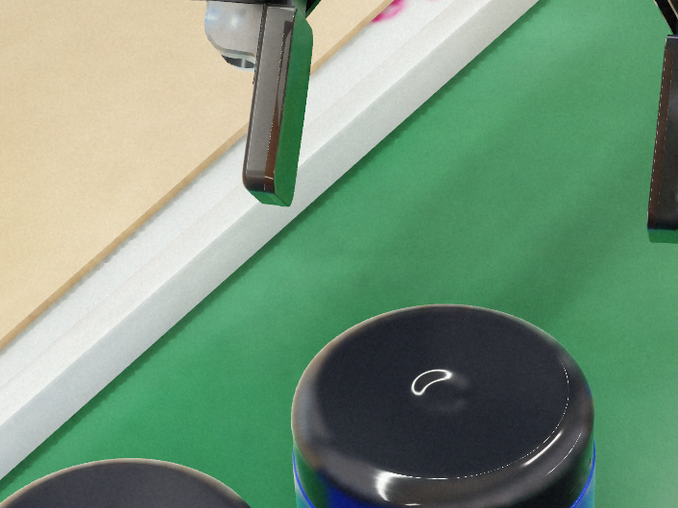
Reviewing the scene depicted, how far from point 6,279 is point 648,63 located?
0.193 meters

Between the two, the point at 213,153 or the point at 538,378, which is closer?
the point at 538,378

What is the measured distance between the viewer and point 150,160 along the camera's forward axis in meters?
0.534

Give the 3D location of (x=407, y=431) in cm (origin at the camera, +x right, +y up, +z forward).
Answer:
(1.3, -3.3, 39.9)

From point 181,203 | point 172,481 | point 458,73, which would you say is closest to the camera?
point 172,481

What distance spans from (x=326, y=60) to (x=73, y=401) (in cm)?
13.4

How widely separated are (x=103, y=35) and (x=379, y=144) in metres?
0.083

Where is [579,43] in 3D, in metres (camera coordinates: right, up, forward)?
(0.067, 0.059, 0.595)

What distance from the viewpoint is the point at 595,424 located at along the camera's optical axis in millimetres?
476

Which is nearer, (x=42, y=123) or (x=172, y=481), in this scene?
(x=172, y=481)

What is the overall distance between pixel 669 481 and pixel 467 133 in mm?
137

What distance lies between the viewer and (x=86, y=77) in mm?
565

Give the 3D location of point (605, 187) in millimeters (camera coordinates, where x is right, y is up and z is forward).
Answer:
(68, 17, 543)

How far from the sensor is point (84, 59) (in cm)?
57.2

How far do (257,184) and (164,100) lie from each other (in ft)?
0.462

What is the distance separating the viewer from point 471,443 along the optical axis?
1.297 ft

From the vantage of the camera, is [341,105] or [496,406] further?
[341,105]

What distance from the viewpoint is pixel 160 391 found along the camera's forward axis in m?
0.492

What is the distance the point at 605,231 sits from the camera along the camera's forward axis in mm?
529

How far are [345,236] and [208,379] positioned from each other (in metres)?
0.060

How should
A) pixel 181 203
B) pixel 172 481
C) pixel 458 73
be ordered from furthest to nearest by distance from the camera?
pixel 458 73 > pixel 181 203 > pixel 172 481

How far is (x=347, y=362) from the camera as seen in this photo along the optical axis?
41.5 cm

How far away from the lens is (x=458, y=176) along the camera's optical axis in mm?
550
